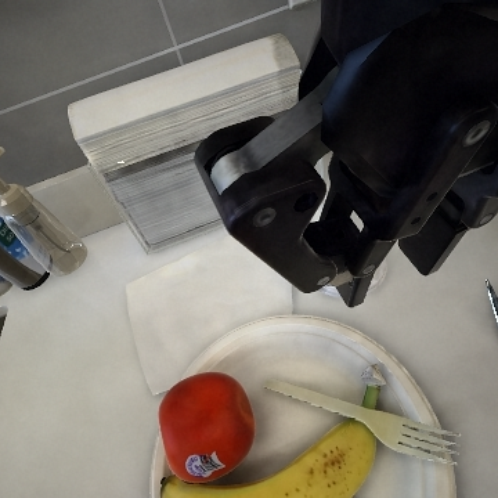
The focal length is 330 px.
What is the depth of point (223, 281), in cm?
40.3
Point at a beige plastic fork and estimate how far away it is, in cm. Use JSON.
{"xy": [392, 426], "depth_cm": 24.8}
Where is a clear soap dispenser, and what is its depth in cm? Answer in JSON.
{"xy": [38, 222], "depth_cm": 42.8}
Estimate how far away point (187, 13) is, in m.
0.391
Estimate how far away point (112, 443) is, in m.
0.310
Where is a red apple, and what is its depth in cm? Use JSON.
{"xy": [188, 412], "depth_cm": 23.6}
